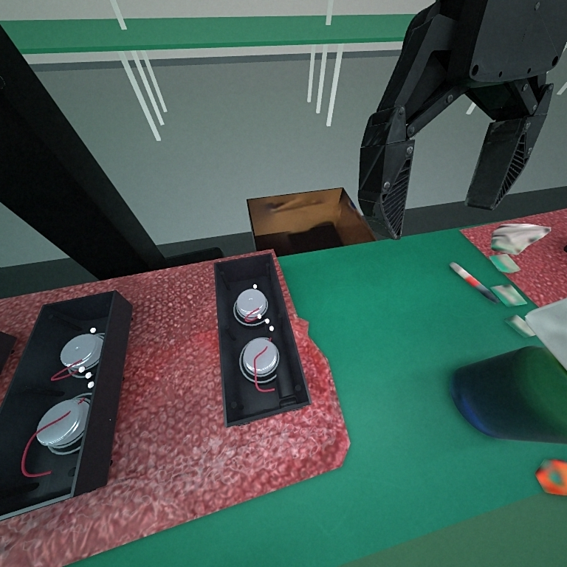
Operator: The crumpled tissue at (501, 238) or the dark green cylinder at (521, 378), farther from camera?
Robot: the crumpled tissue
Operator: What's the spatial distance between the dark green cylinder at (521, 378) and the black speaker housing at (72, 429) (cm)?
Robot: approx. 46.3 cm
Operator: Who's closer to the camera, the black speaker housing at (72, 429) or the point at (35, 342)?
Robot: the black speaker housing at (72, 429)
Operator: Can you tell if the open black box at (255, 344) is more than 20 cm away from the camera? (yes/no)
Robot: yes
